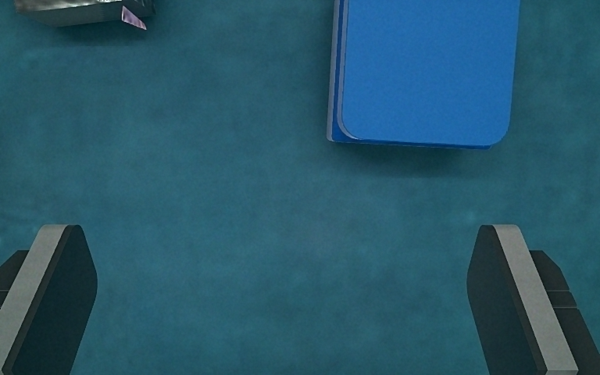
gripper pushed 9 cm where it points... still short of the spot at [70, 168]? yes
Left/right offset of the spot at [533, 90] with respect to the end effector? right by 11.3 cm
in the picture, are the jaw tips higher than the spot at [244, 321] yes
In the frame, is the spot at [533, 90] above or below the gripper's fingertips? above
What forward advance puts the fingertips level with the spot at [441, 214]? approximately 11.0 cm
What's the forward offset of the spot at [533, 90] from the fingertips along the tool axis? approximately 14.4 cm
